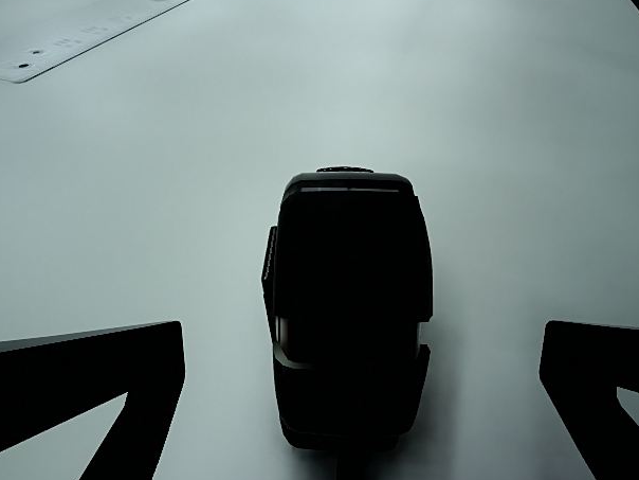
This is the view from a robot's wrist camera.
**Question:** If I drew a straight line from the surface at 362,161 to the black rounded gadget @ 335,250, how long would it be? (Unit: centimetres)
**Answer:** 18.1 cm

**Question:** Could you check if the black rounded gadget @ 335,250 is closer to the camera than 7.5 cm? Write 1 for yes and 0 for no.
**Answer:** 0

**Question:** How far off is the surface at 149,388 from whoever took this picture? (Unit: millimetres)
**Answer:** 73 mm

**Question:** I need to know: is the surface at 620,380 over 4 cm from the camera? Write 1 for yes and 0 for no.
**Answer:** 1

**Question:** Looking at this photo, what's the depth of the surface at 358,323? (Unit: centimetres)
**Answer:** 9.5 cm

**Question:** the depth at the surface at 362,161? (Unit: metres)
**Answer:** 0.266 m

